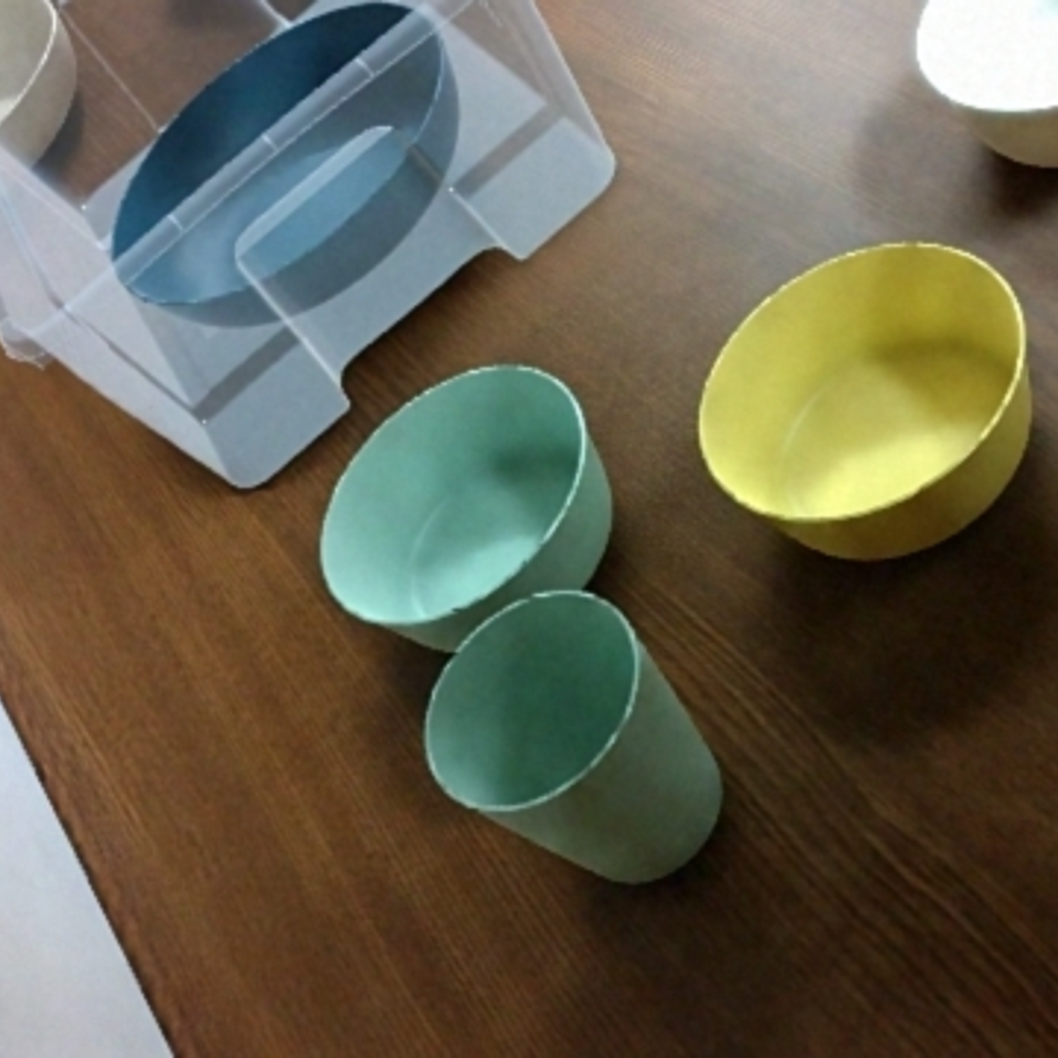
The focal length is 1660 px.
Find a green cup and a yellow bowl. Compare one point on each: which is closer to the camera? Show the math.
Green cup: at (539, 721), depth ≈ 56.0 cm
Yellow bowl: at (894, 339), depth ≈ 62.5 cm
Compare the depths: 56.0 < 62.5
Closer to the camera: green cup
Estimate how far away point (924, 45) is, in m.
0.66
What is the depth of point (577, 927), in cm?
55.7
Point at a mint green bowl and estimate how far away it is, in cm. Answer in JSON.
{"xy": [512, 486], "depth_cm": 68.8}
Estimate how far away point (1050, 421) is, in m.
0.58
